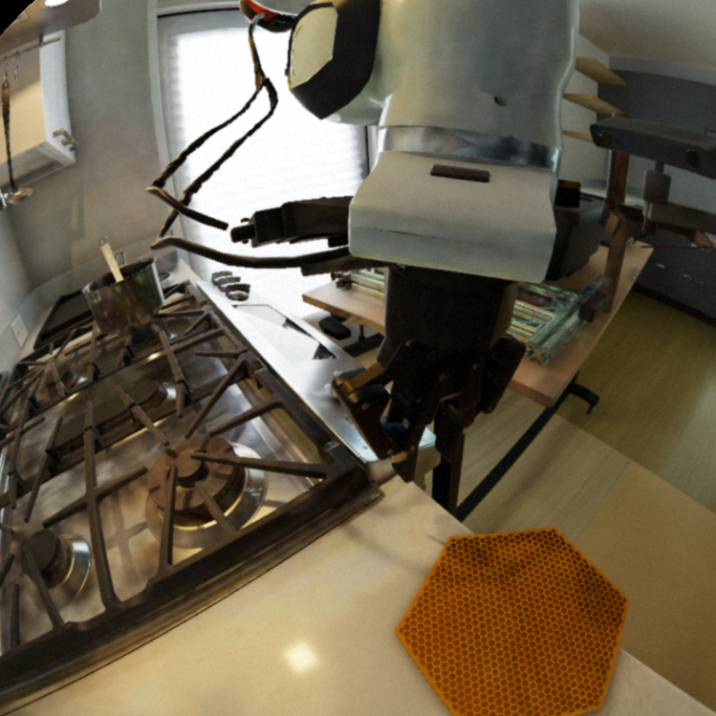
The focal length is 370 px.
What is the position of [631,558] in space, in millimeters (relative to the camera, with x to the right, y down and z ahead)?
(972, 714, 939)

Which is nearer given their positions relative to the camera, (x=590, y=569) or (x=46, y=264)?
(x=590, y=569)

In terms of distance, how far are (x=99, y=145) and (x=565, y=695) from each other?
183.0 cm

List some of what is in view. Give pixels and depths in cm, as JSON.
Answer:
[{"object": "metal pot", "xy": [139, 308], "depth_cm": 64.2}, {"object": "orange hexagonal trivet", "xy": [481, 624], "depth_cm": 21.6}]

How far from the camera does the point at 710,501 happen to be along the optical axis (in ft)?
3.33

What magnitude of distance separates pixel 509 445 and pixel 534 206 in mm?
1608

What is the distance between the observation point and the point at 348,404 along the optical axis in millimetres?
192

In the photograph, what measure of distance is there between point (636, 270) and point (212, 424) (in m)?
1.15

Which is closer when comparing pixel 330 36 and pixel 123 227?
pixel 330 36

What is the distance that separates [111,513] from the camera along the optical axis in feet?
1.24

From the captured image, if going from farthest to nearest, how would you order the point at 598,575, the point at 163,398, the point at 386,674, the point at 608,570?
1. the point at 608,570
2. the point at 163,398
3. the point at 598,575
4. the point at 386,674

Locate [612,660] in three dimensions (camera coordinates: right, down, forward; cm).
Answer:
(18.0, 21.9, 16.0)

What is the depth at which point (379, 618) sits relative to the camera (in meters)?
0.24

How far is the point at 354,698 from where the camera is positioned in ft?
0.60

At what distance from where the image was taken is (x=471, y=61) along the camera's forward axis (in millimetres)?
104

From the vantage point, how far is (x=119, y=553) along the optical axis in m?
0.33

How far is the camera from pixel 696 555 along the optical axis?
845mm

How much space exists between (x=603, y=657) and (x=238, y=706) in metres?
0.28
